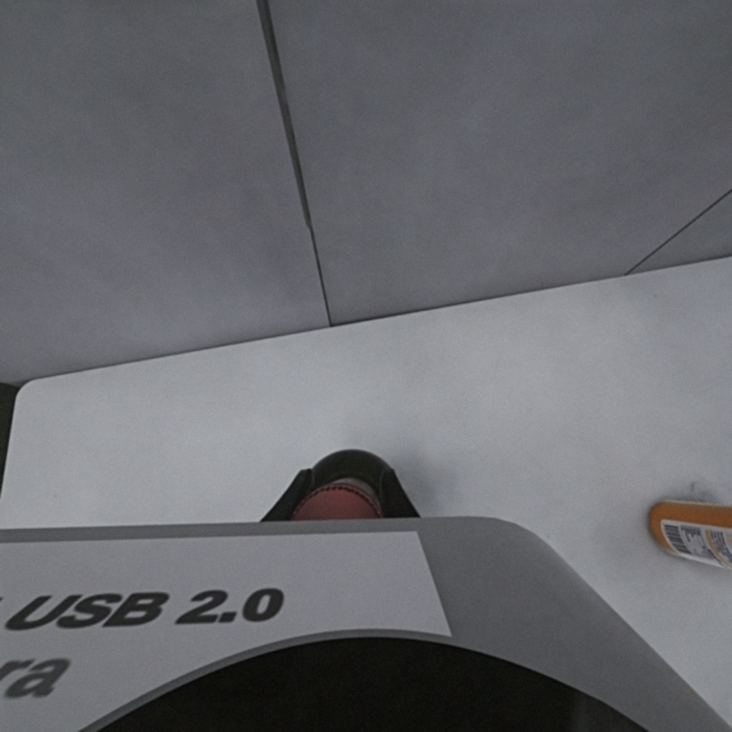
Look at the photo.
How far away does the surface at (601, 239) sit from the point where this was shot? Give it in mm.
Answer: 352 mm.
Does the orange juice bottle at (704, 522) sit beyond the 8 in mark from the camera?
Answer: Yes.
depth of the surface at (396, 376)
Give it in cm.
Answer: 40 cm.
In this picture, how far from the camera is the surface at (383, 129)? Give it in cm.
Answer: 19 cm.
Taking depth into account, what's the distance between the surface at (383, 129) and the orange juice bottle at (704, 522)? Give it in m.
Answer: 0.42 m.
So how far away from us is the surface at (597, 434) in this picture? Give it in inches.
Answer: 15 in.
